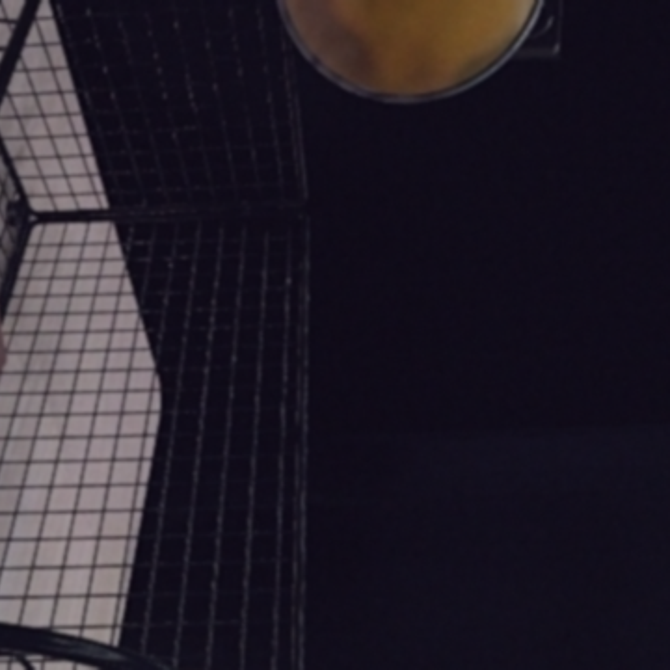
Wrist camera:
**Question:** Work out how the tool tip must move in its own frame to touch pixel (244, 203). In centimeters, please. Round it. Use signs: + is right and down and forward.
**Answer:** -6, +9, +36

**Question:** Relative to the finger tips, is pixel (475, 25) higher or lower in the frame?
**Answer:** higher

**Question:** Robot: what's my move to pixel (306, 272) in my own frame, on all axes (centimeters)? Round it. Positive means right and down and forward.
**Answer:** -2, +12, +32

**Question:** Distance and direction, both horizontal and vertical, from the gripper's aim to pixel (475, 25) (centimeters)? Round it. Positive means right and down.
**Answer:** +3, -2

